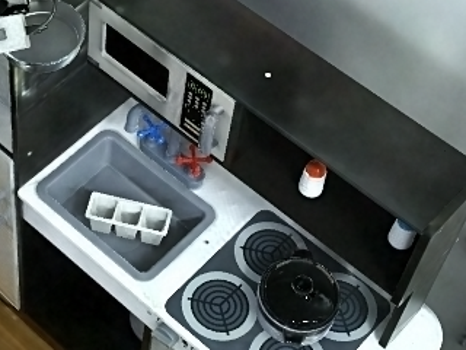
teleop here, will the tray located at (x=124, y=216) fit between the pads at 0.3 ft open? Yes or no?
yes

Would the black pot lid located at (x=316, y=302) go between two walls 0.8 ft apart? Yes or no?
yes

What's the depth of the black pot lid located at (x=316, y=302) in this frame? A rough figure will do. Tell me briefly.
Estimated at 6 ft.

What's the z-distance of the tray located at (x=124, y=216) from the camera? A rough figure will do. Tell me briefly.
7 ft or so.

